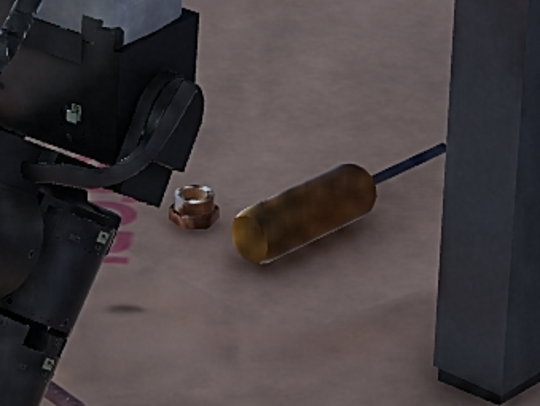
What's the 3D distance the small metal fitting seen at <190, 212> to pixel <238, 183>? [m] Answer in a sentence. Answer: I'd say 0.06 meters.
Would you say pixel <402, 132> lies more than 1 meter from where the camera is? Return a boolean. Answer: True
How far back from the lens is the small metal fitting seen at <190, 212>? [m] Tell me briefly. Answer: Looks like 2.33 meters.
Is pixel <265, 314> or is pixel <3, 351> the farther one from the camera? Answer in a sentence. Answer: The more distant is pixel <265, 314>.
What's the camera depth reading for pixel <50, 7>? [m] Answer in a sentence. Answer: I'd say 1.75 meters.
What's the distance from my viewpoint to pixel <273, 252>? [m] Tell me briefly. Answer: 2.29 meters, roughly.
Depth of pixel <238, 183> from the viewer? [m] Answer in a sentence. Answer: Its depth is about 2.39 meters.
